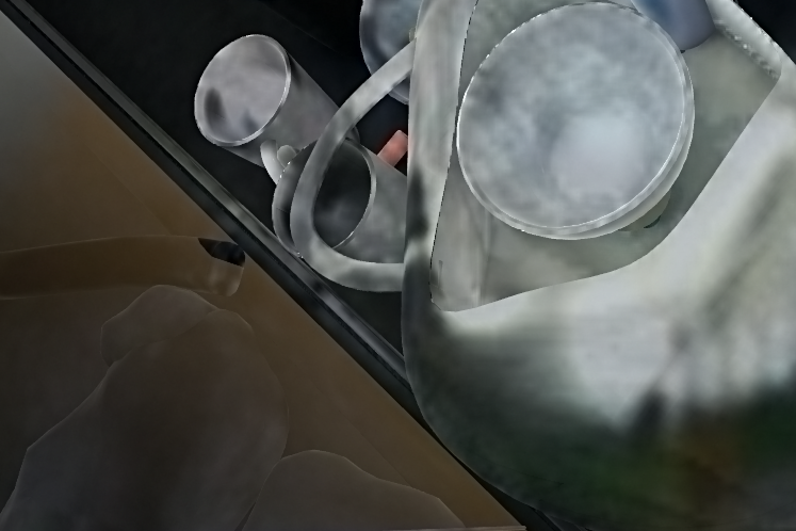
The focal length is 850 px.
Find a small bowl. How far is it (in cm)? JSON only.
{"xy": [562, 123], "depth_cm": 47.8}
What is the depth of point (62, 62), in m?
0.961
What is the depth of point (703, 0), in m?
0.445
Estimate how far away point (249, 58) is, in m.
0.684
